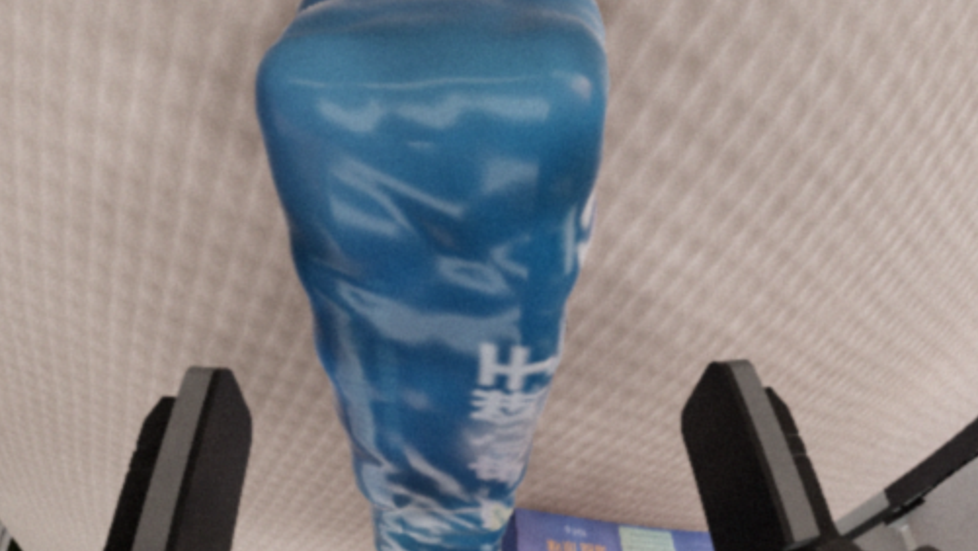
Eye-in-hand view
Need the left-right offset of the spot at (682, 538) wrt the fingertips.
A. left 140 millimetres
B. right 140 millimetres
B

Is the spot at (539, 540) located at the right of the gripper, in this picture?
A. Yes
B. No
A

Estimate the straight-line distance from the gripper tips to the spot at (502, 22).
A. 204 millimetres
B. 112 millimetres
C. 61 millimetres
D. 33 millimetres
C

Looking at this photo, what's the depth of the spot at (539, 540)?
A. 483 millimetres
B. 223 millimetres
B

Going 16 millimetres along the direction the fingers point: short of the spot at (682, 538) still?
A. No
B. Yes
B

